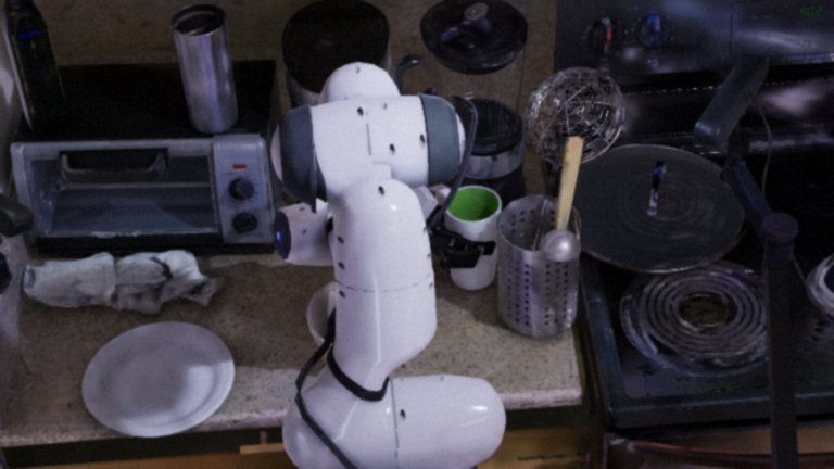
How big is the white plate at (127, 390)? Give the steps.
True span ≈ 21.9 cm
Opposite edges: (82, 394), (233, 364)
Apparent span = √((233 - 82)² + (394 - 364)²) = 154 px
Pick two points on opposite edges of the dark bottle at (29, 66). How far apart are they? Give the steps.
True span ≈ 6.8 cm
Opposite edges: (13, 71), (55, 59)
Apparent span = √((55 - 13)² + (71 - 59)²) = 44 px
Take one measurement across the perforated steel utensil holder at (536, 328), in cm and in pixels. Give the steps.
True span ≈ 21.1 cm
Opposite edges: (538, 195), (538, 338)
Apparent span = 338 - 195 = 143 px
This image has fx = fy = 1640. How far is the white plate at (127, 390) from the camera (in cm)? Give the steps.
Depth = focal length · true span / apparent span = 1640 · 21.9 / 154 = 233.2 cm
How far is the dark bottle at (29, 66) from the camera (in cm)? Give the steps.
Depth = focal length · true span / apparent span = 1640 · 6.8 / 44 = 253.5 cm
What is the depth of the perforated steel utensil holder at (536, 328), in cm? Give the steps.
Depth = focal length · true span / apparent span = 1640 · 21.1 / 143 = 242.0 cm
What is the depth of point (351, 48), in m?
2.424
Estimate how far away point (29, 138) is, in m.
2.477
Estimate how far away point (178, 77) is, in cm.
257.0
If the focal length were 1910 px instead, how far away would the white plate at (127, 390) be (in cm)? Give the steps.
Depth = focal length · true span / apparent span = 1910 · 21.9 / 154 = 271.6 cm
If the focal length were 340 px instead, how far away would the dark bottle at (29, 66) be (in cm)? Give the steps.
Depth = focal length · true span / apparent span = 340 · 6.8 / 44 = 52.5 cm
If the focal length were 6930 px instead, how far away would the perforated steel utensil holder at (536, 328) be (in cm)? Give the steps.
Depth = focal length · true span / apparent span = 6930 · 21.1 / 143 = 1022.5 cm
